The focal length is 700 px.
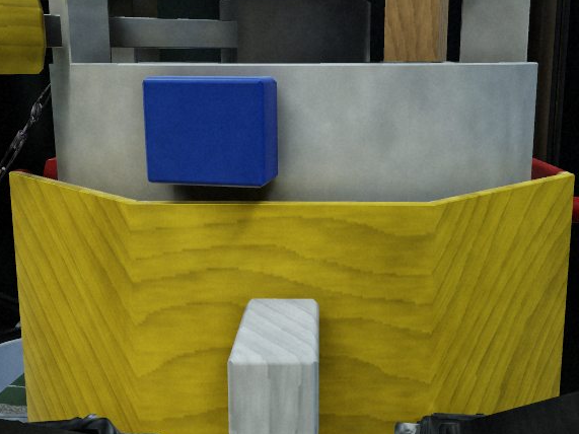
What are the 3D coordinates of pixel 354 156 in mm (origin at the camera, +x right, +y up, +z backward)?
(11, 10, -116)

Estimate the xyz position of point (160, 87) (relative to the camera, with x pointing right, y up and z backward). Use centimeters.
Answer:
(-2.0, 2.0, -10.9)

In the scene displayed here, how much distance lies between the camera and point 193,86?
0.11 metres

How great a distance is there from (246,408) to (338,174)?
0.04m

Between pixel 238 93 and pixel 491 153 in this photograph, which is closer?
pixel 238 93

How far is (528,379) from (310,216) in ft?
0.21

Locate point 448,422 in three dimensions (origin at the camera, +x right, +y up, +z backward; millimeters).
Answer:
(19, -24, -82)

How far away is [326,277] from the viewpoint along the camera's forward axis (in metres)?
0.12

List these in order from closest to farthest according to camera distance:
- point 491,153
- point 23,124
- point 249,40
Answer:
point 491,153
point 249,40
point 23,124

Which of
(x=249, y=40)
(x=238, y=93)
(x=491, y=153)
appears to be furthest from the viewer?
(x=249, y=40)

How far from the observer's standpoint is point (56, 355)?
144mm

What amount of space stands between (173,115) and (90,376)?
0.06 metres

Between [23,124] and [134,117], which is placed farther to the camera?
[23,124]

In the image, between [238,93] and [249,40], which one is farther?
[249,40]

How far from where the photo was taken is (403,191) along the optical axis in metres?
0.12

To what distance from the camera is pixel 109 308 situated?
0.406ft

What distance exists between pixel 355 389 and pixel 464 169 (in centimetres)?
4.4

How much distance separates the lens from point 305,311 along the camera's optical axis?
10.9 centimetres

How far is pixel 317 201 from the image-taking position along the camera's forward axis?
0.12 m

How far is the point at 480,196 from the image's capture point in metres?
0.12

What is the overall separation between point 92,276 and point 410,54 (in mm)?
190

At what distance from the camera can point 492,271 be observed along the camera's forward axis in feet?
0.41
